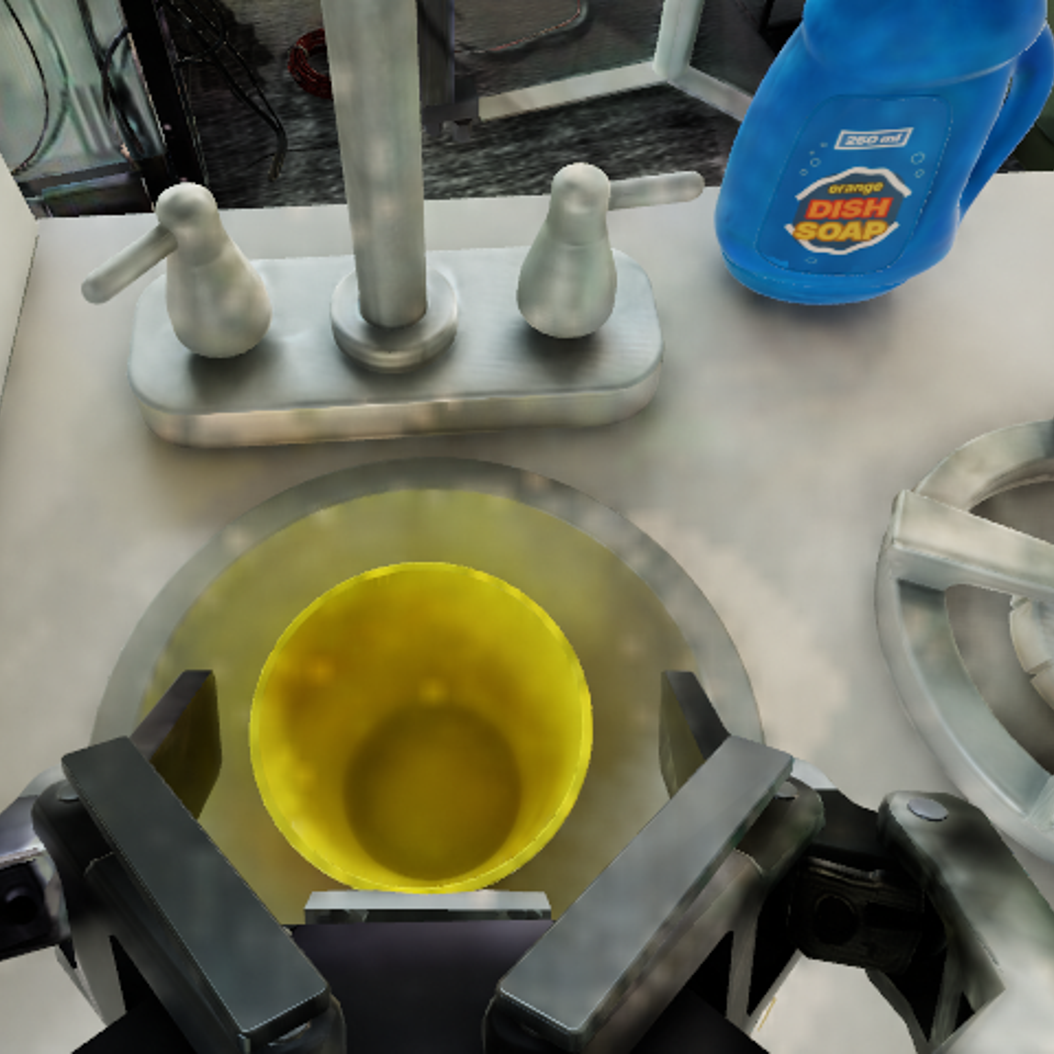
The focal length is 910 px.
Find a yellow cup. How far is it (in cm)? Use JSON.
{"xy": [391, 666], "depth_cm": 26.0}
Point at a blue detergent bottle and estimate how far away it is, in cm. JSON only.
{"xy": [815, 214], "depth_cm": 25.5}
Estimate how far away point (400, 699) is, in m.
0.279
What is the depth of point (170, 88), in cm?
149.9
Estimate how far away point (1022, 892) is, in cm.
10.7
